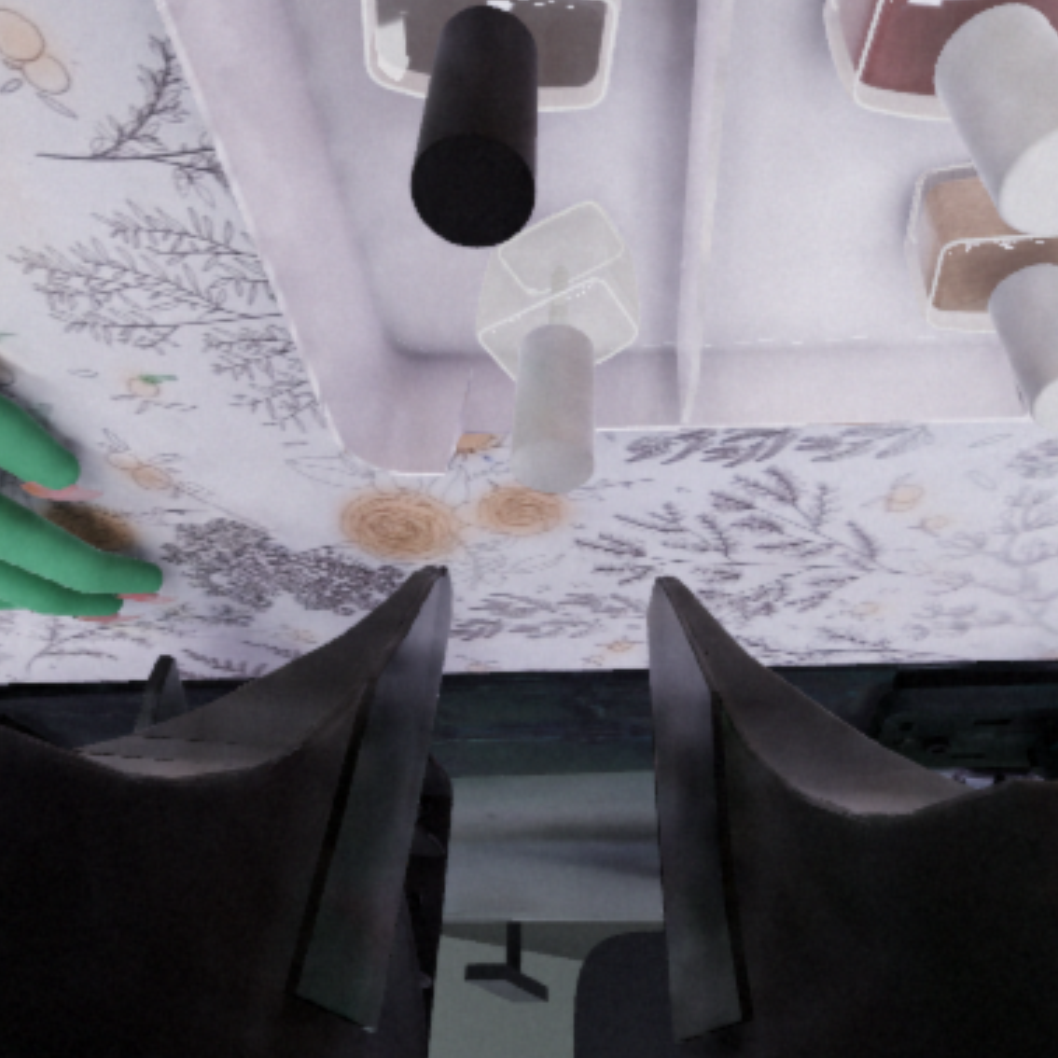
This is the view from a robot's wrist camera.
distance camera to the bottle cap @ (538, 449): 14.8 centimetres
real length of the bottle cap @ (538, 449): 3.3 centimetres
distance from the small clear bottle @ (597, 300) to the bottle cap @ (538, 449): 3.6 centimetres
